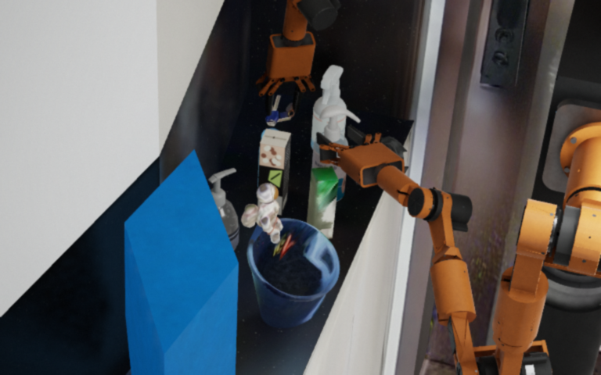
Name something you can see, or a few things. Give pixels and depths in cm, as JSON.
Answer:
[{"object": "white astronaut figurine", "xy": [260, 212], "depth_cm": 216.8}, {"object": "blue round bucket", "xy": [293, 286], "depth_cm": 226.1}, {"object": "large blue bag", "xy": [186, 303], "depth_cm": 176.3}]

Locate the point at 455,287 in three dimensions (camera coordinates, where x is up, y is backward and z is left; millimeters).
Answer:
(-156, -2080, -242)

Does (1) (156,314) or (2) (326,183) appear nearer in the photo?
(1) (156,314)

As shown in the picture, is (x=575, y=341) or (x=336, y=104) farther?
(x=336, y=104)

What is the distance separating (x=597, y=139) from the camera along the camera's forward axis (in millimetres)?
1850

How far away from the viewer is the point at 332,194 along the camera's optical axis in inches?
93.20

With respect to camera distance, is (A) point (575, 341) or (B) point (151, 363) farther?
(A) point (575, 341)

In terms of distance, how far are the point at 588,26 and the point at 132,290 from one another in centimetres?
77.8

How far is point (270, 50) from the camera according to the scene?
8.297ft

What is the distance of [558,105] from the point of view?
73.52 inches

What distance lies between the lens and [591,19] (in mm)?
1996

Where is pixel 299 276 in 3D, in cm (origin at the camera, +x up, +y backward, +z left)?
(-15.4, -228.1, 0.2)

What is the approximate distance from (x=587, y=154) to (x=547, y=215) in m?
0.158

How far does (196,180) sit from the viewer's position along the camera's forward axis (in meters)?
1.968

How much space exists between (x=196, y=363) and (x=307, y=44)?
89.6cm

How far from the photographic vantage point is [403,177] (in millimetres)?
2207

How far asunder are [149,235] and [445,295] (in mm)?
498

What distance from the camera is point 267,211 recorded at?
2.162m
